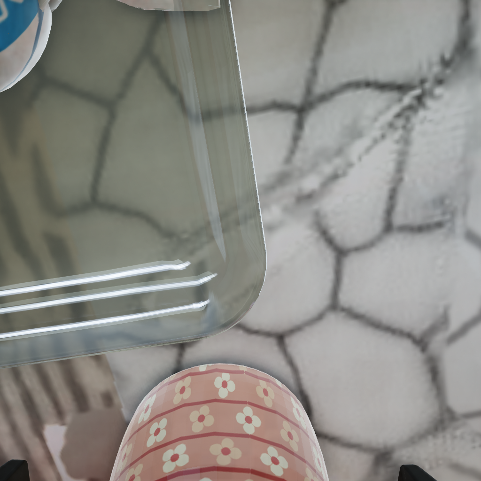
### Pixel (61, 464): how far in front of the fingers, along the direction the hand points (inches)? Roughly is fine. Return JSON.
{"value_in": 1}

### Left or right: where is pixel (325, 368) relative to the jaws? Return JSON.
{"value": "right"}

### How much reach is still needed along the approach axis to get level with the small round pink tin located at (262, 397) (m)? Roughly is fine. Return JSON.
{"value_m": 0.01}

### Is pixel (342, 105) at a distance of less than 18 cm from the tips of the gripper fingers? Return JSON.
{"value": true}

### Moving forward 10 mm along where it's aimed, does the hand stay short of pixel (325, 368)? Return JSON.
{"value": true}

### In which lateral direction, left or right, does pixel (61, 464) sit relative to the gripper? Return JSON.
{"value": "left"}

